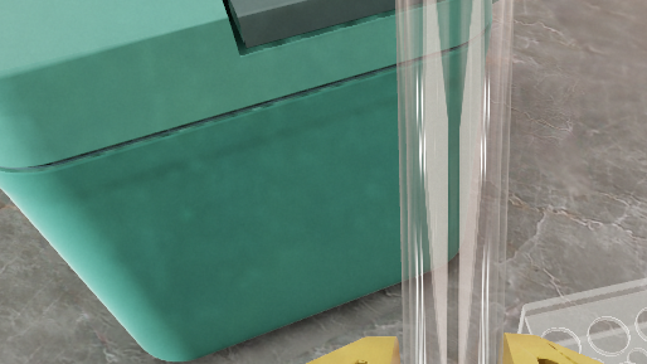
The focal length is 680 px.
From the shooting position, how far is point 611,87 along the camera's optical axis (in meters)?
0.359

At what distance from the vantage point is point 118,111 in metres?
0.183

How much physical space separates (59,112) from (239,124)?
4.3cm

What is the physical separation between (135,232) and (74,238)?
0.016 metres

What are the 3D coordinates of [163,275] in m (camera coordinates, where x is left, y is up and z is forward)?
(0.051, -0.031, 0.234)

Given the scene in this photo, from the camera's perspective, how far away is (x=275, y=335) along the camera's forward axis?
0.287m

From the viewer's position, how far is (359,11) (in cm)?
18.4

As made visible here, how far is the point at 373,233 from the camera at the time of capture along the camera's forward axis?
0.255m

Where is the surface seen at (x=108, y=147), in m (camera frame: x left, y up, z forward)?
(0.054, 0.008, 0.189)

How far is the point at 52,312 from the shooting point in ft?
1.021

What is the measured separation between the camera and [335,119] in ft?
0.673

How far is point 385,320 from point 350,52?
0.134m

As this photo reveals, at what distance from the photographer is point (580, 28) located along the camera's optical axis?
39.6 cm

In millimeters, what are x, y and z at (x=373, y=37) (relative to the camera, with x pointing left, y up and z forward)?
(-14, 40, 189)

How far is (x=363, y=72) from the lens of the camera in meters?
0.195
